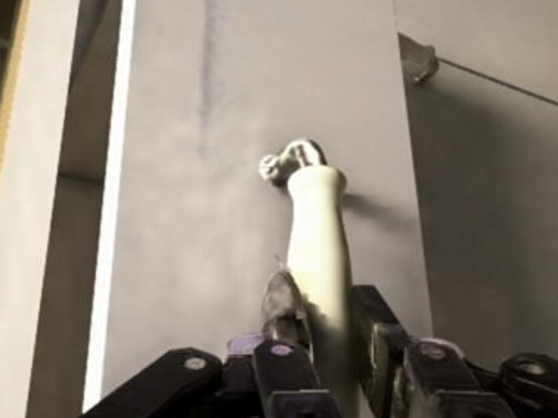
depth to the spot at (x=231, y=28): 233 mm
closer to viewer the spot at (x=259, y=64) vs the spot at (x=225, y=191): the spot at (x=225, y=191)
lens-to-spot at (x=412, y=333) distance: 221 mm
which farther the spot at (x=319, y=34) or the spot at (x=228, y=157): the spot at (x=319, y=34)
